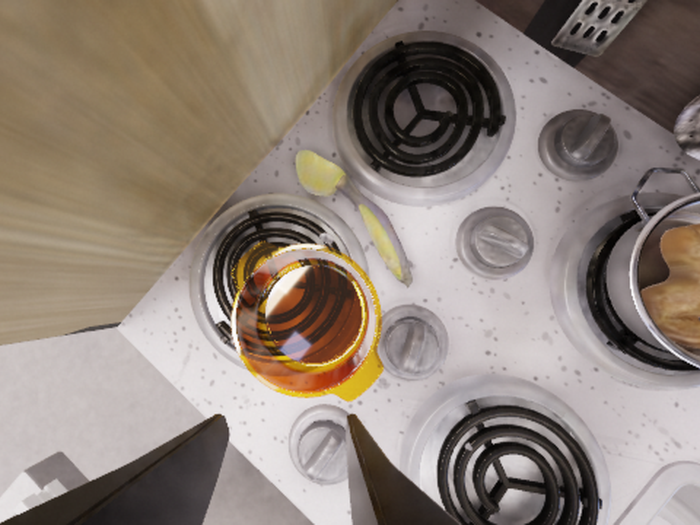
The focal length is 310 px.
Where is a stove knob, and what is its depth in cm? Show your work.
Location: (576, 150)
Endpoints: (582, 115), (586, 167)
Size in pixels = √((586 - 582)² + (167 - 115)²) = 52 px
Real size ≈ 3.7 cm
Distance from the camera = focal length × real size / size in pixels = 310 × 3.7 / 52 = 22.1 cm
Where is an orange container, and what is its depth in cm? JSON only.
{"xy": [318, 305], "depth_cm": 20.9}
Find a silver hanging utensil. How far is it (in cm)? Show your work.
Location: (610, 37)
Endpoints: (579, 5), (615, 36)
Size in pixels = √((615 - 579)² + (36 - 5)²) = 48 px
Real size ≈ 2.9 cm
Distance from the camera = focal length × real size / size in pixels = 310 × 2.9 / 48 = 18.7 cm
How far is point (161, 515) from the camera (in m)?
0.063
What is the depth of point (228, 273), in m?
0.218
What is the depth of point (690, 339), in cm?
18.0
